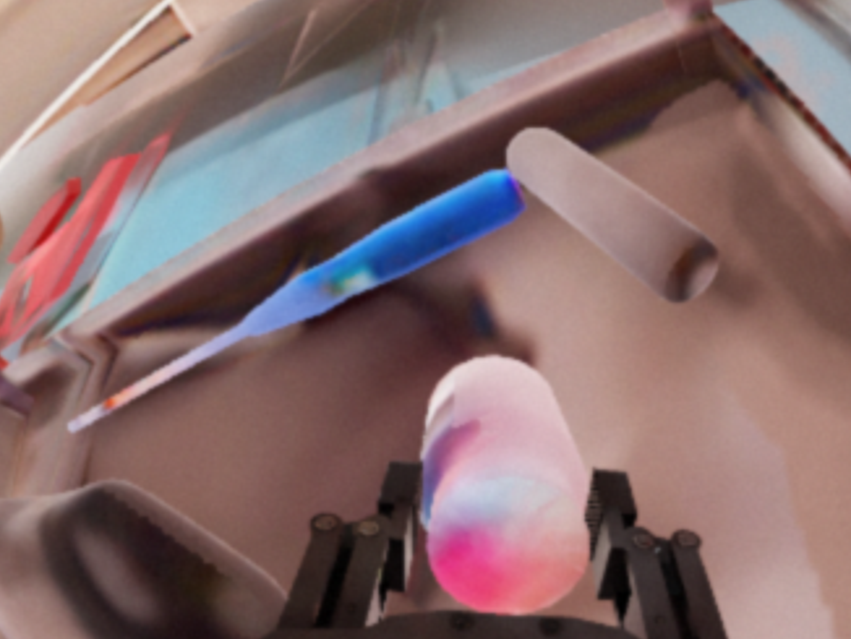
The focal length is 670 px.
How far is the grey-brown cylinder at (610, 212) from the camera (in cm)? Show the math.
Physical size ≈ 3.2 cm
Edges: (590, 238), (632, 185)
Apparent size = √((632 − 590)² + (238 − 185)²) = 68 px
Depth = focal length × physical size ÷ apparent size = 670 × 3.2 ÷ 68 = 31.5 cm
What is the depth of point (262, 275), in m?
0.441
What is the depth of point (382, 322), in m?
0.366
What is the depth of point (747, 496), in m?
0.234
